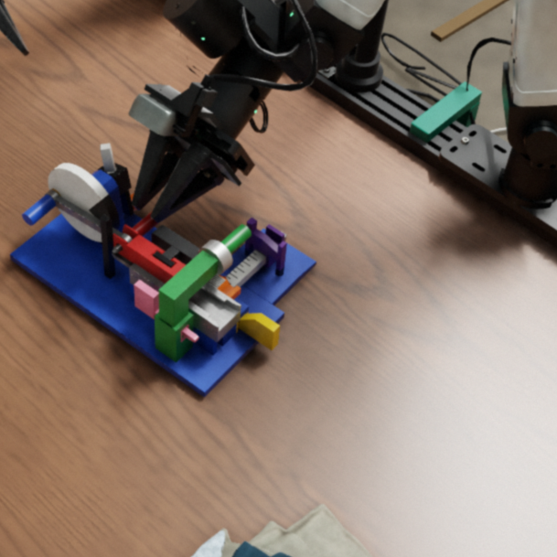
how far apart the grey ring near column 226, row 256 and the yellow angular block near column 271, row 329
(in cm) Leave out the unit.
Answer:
8.1
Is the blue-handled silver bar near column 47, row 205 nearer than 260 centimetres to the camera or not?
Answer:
Yes.
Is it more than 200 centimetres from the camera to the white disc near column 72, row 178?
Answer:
No.
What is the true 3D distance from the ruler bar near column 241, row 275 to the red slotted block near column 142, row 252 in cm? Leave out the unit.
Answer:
10.4
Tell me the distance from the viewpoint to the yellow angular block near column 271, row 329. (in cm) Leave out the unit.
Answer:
106.4
